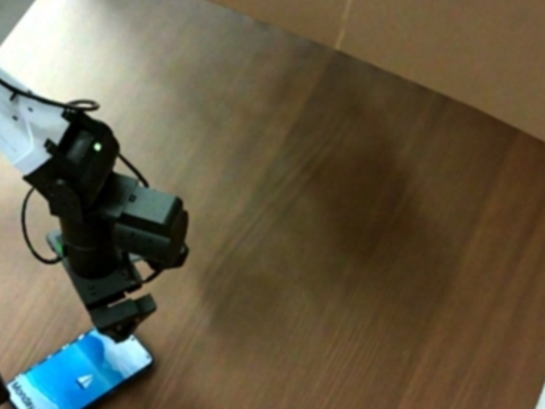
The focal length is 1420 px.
From the lens, the blue screen phone located at (79, 370) is about 1.6 meters away.
The picture puts the point at (5, 113) at a depth of 1.3 meters.
The extra depth of the point at (121, 100) over the point at (120, 308) is 0.3 meters.
